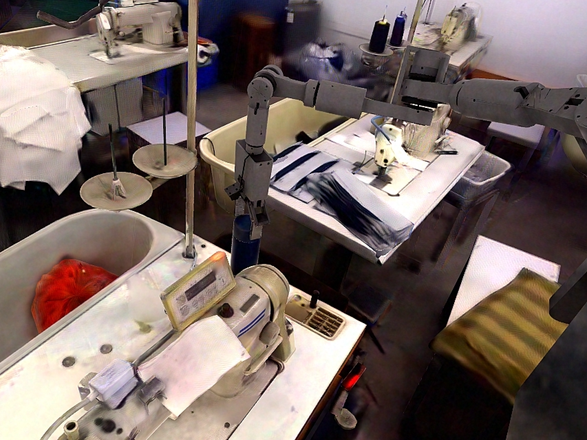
Query: For this photo, is the thread stand located at (131, 189) or the white paper sheet located at (189, 372) closer to the camera?
Result: white paper sheet
Query: depth of the surface at (551, 97)
Give it in mm. Digits only.
Result: 600
Query: Next, the distance between the white paper sheet located at (189, 372) and the surface at (250, 178). Give it in mm. Digits only.
Result: 394
Query: Distance from camera to the beige parts tray located at (300, 313): does it exceed 2200 mm? (Y/N)
Result: N
Query: What distance separates the beige parts tray located at (300, 313) from the white box located at (111, 372) in mm? Digits only.
Result: 536
